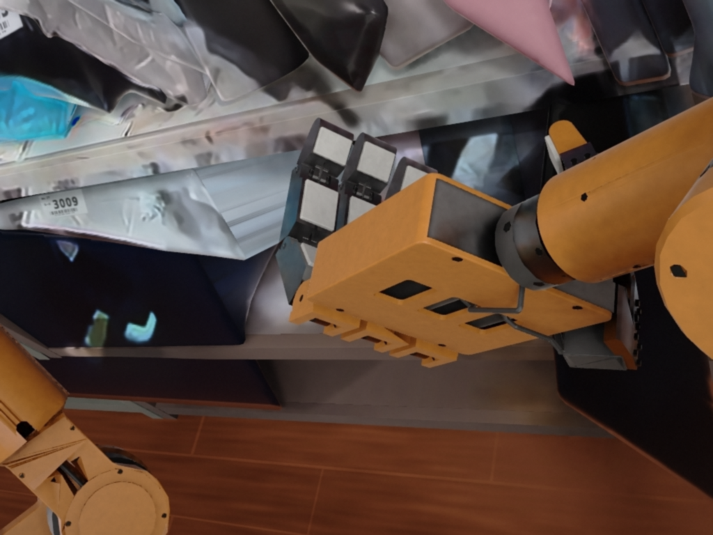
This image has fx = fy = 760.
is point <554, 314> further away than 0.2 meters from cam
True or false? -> true
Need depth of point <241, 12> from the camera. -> Roughly 0.745 meters from the viewpoint.
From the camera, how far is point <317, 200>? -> Depth: 0.524 meters.
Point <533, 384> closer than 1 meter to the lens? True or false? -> false
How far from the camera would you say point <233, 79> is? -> That's 0.803 meters.
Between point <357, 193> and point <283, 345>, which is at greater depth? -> It would be point <283, 345>.
